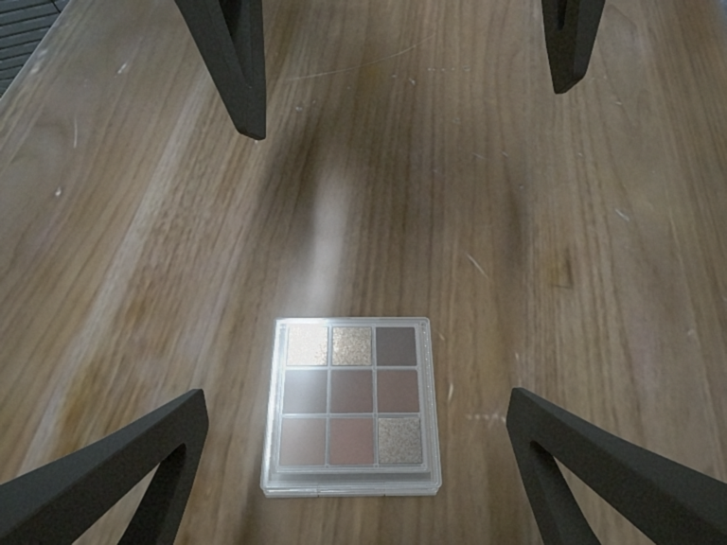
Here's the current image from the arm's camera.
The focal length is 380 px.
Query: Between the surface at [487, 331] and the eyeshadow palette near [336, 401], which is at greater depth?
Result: Looks like the surface at [487, 331].
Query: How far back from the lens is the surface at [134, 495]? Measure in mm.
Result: It's about 150 mm away.
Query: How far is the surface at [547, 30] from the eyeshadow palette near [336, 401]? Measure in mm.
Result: Close to 145 mm.
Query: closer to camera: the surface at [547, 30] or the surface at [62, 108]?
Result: Looks like the surface at [547, 30].
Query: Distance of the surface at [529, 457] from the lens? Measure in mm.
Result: I'd estimate 100 mm.
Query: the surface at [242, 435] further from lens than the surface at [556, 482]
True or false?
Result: True.
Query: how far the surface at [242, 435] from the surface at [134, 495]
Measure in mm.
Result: 45 mm
